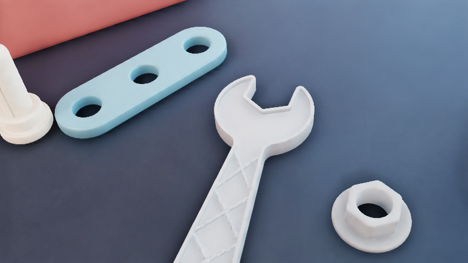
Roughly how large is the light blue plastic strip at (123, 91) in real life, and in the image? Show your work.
Real span ~ 10.1 cm
Endpoints: (59, 127), (224, 37)
Apparent span = sqrt((224 - 59)**2 + (127 - 37)**2) = 188 px
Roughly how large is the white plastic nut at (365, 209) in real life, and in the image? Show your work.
Real span ~ 2.9 cm
Endpoints: (351, 186), (390, 250)
Apparent span = sqrt((390 - 351)**2 + (250 - 186)**2) = 75 px
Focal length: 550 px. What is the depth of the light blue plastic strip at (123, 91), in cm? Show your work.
Depth = focal length * real span / apparent span = 550 * 10.1 / 188 = 29.5 cm
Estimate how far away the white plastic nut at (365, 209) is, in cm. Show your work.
Depth = focal length * real span / apparent span = 550 * 2.9 / 75 = 21.3 cm
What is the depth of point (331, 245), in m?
0.22
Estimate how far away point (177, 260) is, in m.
0.21
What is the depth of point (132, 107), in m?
0.27
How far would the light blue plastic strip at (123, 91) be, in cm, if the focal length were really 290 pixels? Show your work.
Depth = focal length * real span / apparent span = 290 * 10.1 / 188 = 15.6 cm
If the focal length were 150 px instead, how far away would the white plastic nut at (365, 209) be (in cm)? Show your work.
Depth = focal length * real span / apparent span = 150 * 2.9 / 75 = 5.8 cm
